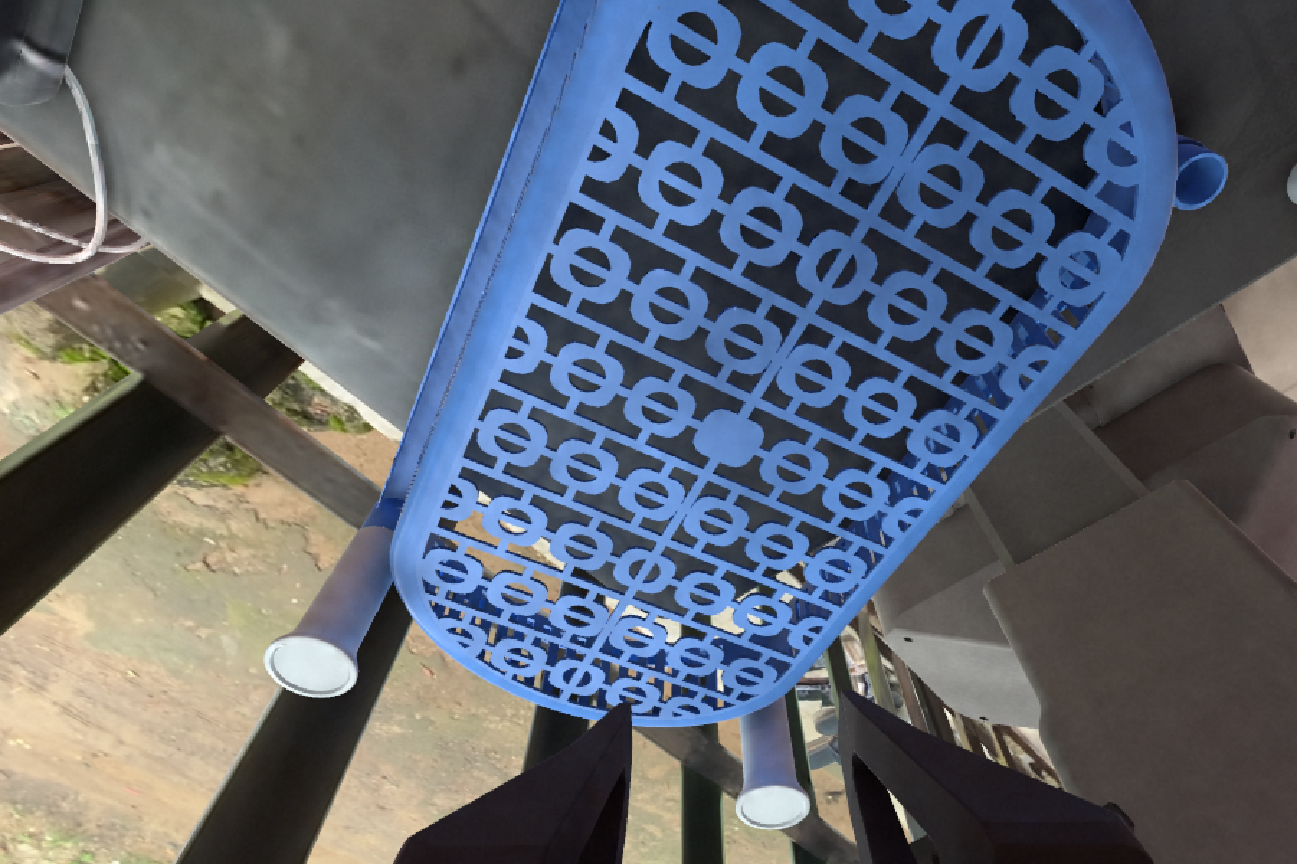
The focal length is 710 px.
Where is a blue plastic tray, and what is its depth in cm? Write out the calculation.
Position in the image: (454, 388)
Endpoints: (526, 95), (971, 482)
Apparent size = √((971 − 526)² + (482 − 95)²) = 590 px
True size ≈ 19.7 cm
Distance = focal length × true size ÷ apparent size = 710 × 19.7 ÷ 590 = 23.7 cm
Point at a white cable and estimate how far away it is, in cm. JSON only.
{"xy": [87, 123], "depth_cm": 23.4}
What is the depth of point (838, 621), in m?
0.278
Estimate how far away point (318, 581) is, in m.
1.656
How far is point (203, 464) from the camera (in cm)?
141.8
